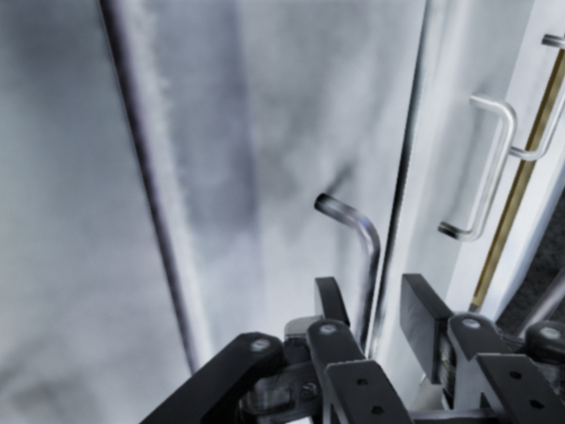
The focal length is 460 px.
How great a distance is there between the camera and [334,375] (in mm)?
94

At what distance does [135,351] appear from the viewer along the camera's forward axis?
0.16 metres

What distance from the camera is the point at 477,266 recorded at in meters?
0.56

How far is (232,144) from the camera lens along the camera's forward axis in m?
0.14

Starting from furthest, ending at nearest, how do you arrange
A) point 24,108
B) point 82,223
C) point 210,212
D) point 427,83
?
point 427,83 > point 210,212 > point 82,223 > point 24,108

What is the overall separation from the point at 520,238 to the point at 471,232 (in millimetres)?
266

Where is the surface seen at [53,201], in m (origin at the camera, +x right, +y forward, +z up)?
(-0.057, 0.116, 0.003)

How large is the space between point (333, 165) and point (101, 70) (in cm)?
10.6

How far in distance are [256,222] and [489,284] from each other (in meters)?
0.55

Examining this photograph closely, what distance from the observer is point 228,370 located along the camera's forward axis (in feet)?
0.34

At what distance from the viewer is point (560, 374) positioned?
0.11 metres

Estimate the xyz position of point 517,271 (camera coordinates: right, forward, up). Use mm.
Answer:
(316, 612, -79)

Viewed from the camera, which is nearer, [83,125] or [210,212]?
[83,125]

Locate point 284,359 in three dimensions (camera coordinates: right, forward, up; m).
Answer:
(0.001, 0.119, -0.038)

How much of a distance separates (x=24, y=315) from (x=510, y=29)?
11.62 inches

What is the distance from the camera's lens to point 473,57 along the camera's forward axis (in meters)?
0.25

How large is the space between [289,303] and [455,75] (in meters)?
0.15

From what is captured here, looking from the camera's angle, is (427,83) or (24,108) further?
(427,83)

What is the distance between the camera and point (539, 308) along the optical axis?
71.9 cm

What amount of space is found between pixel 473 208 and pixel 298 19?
0.33 m

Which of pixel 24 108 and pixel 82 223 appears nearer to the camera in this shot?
pixel 24 108

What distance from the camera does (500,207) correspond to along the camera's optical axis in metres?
0.52

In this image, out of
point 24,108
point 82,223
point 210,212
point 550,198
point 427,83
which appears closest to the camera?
point 24,108
